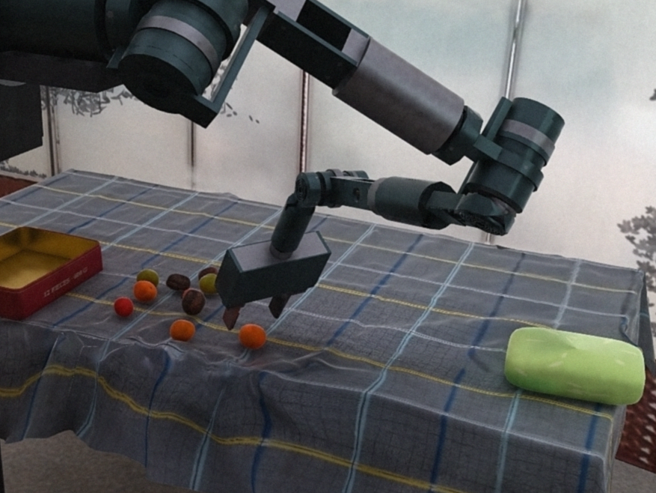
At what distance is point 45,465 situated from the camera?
2164 mm

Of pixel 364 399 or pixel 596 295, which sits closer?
pixel 364 399

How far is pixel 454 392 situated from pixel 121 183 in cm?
108.0

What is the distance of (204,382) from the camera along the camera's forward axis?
4.555ft

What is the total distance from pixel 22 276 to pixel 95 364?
0.315m

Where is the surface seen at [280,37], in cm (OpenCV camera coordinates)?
(-4.4, -19.5, 88.1)

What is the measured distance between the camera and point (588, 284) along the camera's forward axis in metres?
1.737

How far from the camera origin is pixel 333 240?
1.881 meters

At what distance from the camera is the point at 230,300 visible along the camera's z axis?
4.350ft

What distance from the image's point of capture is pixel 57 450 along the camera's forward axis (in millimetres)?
2220

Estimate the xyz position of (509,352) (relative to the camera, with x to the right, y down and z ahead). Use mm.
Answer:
(267, 156, 1386)

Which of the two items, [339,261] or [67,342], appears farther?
[339,261]

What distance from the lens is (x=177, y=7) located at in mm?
799

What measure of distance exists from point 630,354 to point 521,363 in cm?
16.8

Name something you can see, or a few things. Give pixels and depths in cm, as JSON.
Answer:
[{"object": "orange mandarin", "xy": [256, 337], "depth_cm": 143.4}, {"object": "light green rounded block", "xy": [620, 383], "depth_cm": 132.0}]

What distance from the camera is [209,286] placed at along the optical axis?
1.600 m

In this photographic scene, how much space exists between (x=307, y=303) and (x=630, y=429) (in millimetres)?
986

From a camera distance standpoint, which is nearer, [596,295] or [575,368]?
[575,368]
